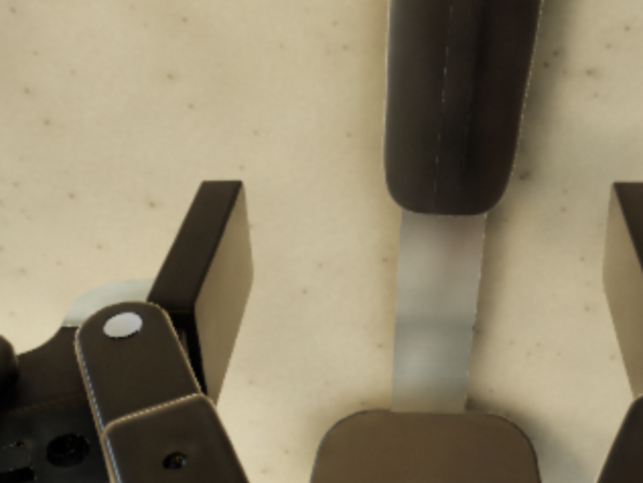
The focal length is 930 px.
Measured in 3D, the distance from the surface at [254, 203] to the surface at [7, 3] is 7.2 cm.
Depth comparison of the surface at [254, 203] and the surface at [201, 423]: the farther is the surface at [254, 203].
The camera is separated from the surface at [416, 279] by 23.1 cm.
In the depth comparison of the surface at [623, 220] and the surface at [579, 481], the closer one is the surface at [623, 220].
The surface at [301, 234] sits 23.7 cm from the camera.
